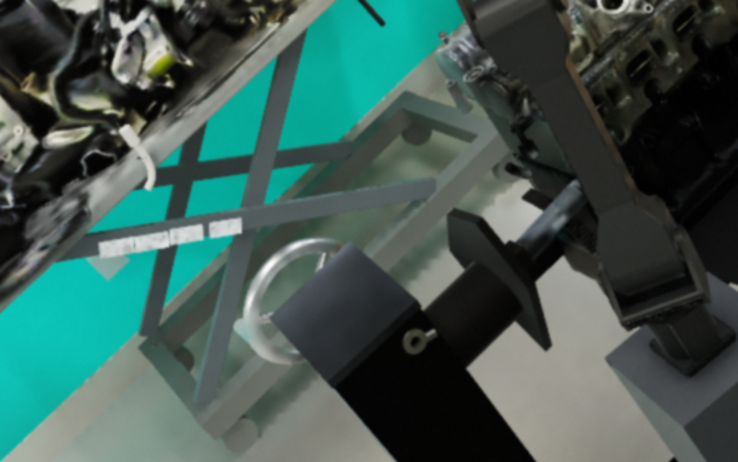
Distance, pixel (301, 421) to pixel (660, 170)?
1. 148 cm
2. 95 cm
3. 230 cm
1

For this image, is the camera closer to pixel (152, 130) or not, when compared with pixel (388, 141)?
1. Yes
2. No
1

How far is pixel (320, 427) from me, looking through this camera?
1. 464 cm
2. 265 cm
2

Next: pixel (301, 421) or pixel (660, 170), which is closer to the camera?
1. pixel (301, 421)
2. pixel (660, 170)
2

